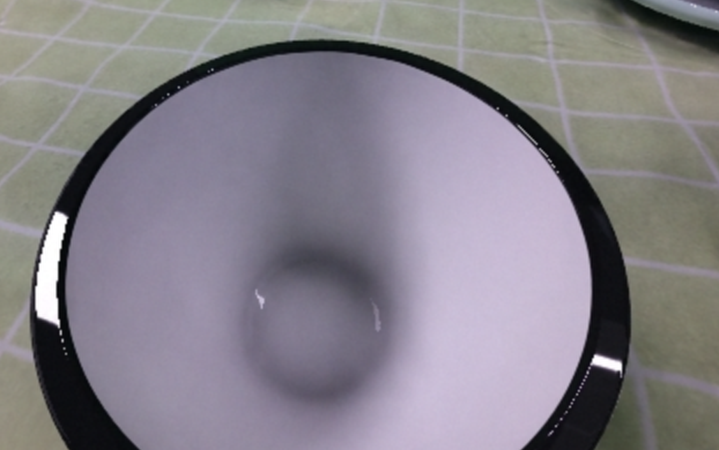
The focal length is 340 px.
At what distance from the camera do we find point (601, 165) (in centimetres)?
15.9

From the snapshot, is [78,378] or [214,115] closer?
[78,378]

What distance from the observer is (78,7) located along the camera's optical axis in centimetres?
18.0

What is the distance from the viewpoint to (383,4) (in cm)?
20.8

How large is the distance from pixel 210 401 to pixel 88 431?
0.034m

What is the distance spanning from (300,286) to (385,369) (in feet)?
0.116

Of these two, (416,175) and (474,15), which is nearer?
(416,175)

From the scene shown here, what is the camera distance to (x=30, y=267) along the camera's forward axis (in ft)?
0.339

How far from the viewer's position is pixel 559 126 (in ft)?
0.569

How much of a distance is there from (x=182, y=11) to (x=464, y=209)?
22.2 cm

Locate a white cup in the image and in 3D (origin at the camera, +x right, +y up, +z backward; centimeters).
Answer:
[328, 263], at (-1.2, -1.3, -11.5)

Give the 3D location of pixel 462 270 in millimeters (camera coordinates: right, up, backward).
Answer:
(20, -9, -79)

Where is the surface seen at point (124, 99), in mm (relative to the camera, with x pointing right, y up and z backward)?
(-119, 63, -146)

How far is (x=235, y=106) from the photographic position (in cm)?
6.6

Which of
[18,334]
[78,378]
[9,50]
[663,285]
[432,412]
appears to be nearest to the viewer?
[78,378]

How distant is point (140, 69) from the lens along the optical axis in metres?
0.157

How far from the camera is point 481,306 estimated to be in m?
0.071
